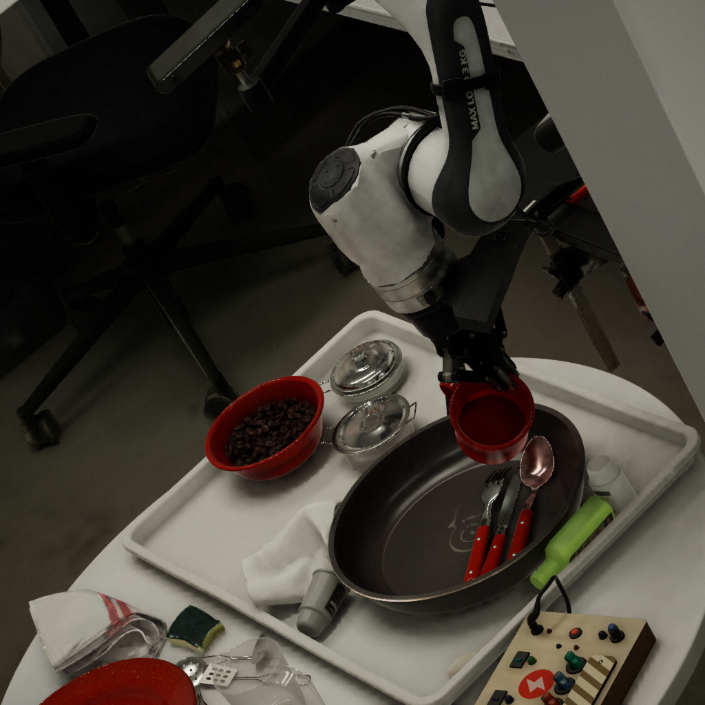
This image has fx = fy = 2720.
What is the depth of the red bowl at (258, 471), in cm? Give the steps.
Actual span ≈ 15.8 cm
Opposite edges: (215, 467), (323, 395)
Span in the image = √((323 − 215)² + (467 − 395)²) = 130 px
Depth = focal length × actual span / span in the image = 2720 × 15.8 / 130 = 330.6 cm
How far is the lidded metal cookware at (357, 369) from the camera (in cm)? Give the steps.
Actual span ≈ 9.5 cm
Opposite edges: (331, 385), (397, 346)
Span in the image = √((397 − 331)² + (385 − 346)²) = 77 px
Depth = focal length × actual span / span in the image = 2720 × 9.5 / 77 = 335.6 cm
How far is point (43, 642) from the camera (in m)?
3.205
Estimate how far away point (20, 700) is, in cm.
321.4
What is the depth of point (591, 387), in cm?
317.9
